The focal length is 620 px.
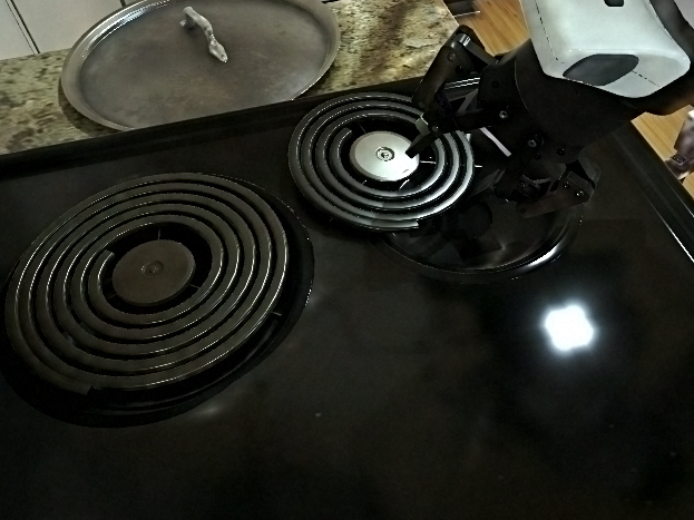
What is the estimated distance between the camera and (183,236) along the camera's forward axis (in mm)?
501

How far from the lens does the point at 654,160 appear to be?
1.525 ft

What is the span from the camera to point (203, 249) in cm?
49.2

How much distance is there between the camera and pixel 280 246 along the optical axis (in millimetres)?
436

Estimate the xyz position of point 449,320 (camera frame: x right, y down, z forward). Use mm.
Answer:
(67, 39, 400)

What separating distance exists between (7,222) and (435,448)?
0.370m

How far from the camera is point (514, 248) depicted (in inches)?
18.33

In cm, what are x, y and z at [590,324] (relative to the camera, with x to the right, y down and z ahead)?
(15.6, 4.1, 38.9)

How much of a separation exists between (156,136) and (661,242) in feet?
1.340

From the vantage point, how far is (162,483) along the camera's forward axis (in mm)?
348

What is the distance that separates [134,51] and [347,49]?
24.3cm

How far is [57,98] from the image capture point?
70.1cm

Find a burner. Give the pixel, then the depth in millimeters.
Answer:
[378, 167], 481 millimeters

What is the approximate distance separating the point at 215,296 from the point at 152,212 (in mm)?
99

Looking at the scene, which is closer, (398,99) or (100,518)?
(100,518)

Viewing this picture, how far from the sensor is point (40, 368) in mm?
386

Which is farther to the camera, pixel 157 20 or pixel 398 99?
pixel 157 20

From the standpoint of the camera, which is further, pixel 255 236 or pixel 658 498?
pixel 255 236
